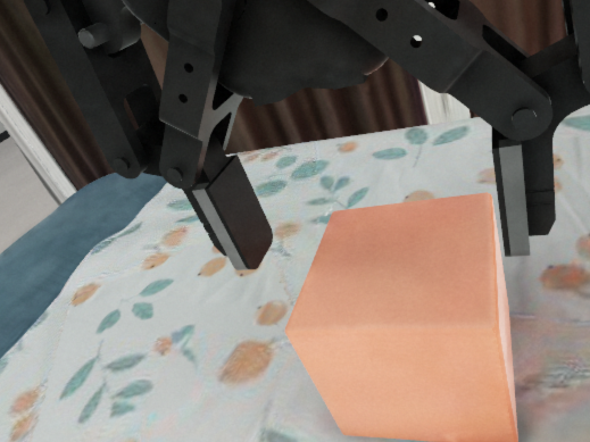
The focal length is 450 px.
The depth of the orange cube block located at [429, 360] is 145 mm.
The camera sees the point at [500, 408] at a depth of 149 mm.
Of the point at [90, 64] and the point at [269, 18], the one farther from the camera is the point at [90, 64].
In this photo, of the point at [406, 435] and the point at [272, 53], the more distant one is the point at [406, 435].
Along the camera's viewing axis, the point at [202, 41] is 107 mm out.
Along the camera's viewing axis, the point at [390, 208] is 194 mm out.
